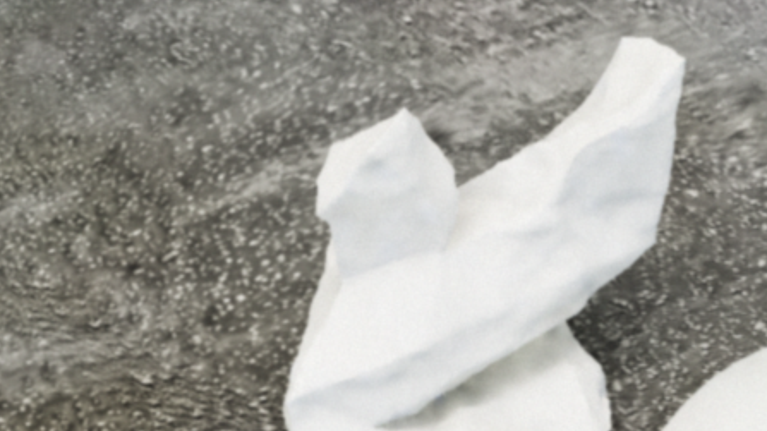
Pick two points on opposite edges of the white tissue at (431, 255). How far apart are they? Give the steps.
True size: about 9.5 cm
Edge pixels: (329, 240), (606, 283)
Apparent size = sqrt((606 - 329)^2 + (283 - 240)^2) = 280 px
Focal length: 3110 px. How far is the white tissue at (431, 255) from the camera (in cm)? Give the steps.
Depth = focal length * true size / apparent size = 3110 * 9.5 / 280 = 105.5 cm
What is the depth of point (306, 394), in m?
0.991
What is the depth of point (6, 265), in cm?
111.5
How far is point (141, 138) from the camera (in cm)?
116.3
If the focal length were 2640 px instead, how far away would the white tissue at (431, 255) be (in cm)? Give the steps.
Depth = focal length * true size / apparent size = 2640 * 9.5 / 280 = 89.6 cm
